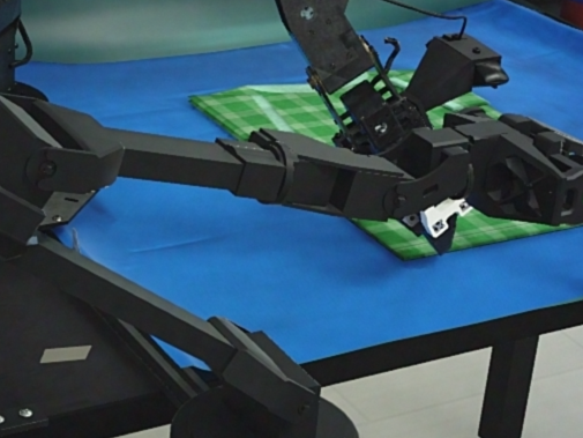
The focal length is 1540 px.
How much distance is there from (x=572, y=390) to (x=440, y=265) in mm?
1338

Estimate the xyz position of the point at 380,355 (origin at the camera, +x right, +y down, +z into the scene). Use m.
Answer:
(0.072, 0.110, 1.244)

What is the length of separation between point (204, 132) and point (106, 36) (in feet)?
0.78

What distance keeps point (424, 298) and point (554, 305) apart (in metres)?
0.11

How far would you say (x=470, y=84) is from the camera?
4.216ft

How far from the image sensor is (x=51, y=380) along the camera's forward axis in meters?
1.15

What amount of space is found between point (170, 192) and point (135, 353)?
314mm

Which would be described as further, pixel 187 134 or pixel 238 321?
pixel 187 134

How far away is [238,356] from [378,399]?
168.7cm

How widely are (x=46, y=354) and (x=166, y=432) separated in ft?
4.12

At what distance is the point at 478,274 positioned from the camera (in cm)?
136.5

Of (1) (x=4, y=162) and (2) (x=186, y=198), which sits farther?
(2) (x=186, y=198)

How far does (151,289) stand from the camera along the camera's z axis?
1.27 m

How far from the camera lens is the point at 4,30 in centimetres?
133.0

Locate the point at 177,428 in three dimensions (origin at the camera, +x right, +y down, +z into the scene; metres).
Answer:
(-0.071, 0.130, 0.953)

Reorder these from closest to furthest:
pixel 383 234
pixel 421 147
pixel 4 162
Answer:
pixel 4 162, pixel 421 147, pixel 383 234

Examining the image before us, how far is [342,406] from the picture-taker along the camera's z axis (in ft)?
8.30

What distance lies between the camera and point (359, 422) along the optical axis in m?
2.49

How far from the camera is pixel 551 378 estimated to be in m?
2.67

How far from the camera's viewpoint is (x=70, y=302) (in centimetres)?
125.6

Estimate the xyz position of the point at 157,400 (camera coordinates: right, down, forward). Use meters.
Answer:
(-0.100, 0.135, 1.143)

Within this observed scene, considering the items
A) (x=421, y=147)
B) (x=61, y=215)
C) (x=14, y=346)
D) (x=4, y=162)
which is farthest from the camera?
(x=61, y=215)

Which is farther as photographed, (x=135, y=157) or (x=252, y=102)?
(x=252, y=102)
